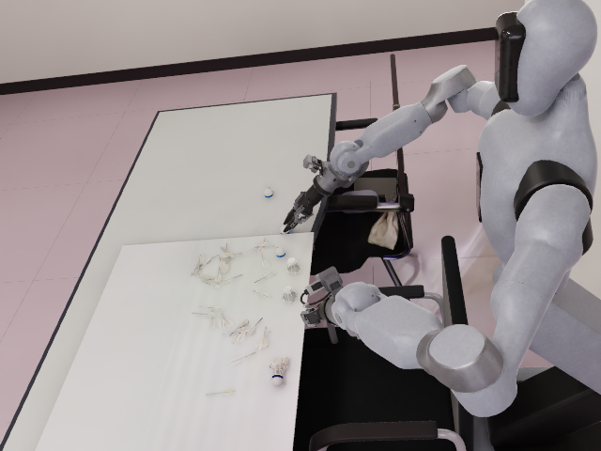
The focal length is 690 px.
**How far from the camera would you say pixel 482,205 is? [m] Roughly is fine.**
approximately 1.4 metres

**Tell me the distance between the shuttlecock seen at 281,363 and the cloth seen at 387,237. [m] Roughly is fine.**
approximately 0.9 metres

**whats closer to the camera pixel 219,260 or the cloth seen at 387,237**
pixel 219,260

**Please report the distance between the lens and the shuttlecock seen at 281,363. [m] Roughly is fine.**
approximately 1.6 metres

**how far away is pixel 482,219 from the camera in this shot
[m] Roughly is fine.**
approximately 1.4 metres

